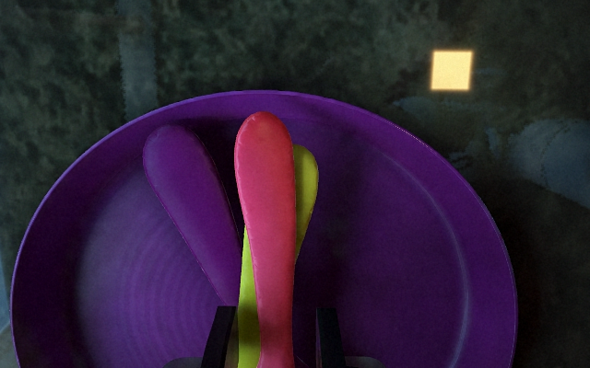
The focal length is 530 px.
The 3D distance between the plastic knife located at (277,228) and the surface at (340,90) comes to 5.6 centimeters.
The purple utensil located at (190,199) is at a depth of 18.2 centimeters.
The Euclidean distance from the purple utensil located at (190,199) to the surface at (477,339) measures 12.5 centimeters.
